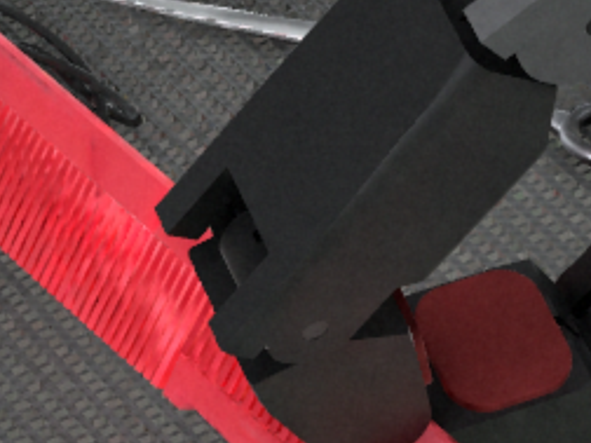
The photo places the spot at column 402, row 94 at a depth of 83.4 centimetres.
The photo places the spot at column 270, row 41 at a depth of 119.1 centimetres.
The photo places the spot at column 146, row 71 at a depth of 118.5 centimetres.
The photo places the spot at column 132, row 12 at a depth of 120.5 centimetres.
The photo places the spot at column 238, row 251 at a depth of 87.6 centimetres.
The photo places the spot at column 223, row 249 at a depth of 88.1 centimetres.
